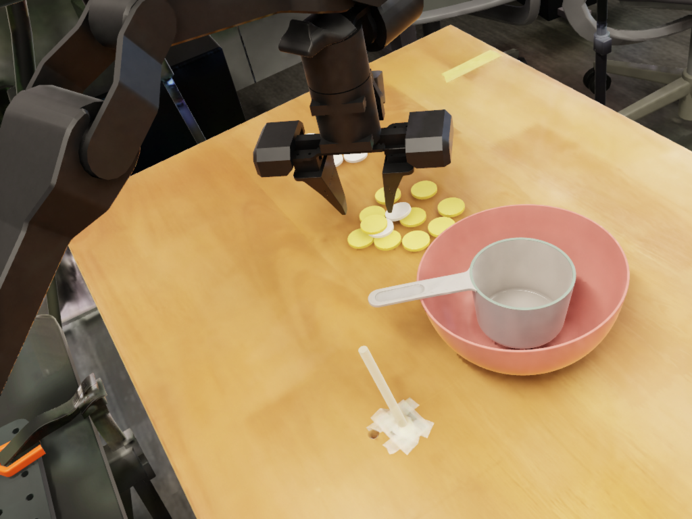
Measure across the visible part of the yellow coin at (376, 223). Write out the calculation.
True size ≈ 2.8 cm
Endpoints: (360, 226), (387, 222)
Apparent size = sqrt((387 - 360)^2 + (226 - 222)^2) = 27 px
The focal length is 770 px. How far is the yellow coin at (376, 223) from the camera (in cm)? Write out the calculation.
Distance = focal length * true size / apparent size = 770 * 2.8 / 27 = 79.9 cm
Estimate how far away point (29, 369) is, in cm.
74.7
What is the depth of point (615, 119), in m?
0.858
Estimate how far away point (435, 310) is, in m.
0.666
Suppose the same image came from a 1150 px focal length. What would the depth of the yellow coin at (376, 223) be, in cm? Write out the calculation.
Distance = focal length * true size / apparent size = 1150 * 2.8 / 27 = 119.3 cm
